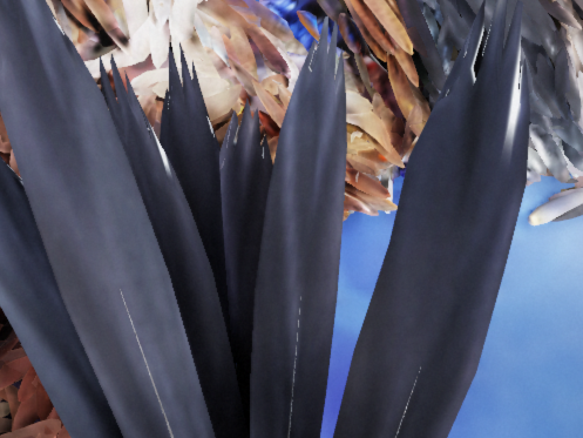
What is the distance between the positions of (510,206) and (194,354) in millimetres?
69

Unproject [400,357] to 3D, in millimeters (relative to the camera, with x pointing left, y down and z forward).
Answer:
(-19, 25, 87)

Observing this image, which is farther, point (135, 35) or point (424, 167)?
point (135, 35)

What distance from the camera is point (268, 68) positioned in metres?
0.194

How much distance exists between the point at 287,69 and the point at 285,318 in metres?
0.119

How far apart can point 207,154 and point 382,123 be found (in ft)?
0.288

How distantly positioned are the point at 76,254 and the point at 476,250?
73 millimetres

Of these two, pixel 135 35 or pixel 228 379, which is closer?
pixel 228 379

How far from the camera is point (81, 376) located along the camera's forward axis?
9.1cm

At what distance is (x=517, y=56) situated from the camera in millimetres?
89

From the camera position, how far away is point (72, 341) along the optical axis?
0.091m

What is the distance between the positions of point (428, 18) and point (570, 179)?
0.098m

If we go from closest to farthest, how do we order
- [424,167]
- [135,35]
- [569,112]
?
[424,167] < [135,35] < [569,112]

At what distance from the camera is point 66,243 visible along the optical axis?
0.087 metres

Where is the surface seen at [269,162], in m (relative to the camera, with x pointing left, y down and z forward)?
(0.006, -0.015, 0.131)

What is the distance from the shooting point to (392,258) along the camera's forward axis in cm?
8.6

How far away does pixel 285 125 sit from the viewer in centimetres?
11.6

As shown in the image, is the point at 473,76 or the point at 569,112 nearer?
the point at 473,76

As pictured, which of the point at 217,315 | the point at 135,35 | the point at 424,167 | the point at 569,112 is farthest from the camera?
the point at 569,112

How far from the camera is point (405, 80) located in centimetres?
18.7

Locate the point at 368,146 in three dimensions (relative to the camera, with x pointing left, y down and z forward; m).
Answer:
(-0.028, -0.027, 0.183)

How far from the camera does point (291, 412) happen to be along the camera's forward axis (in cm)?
10.4
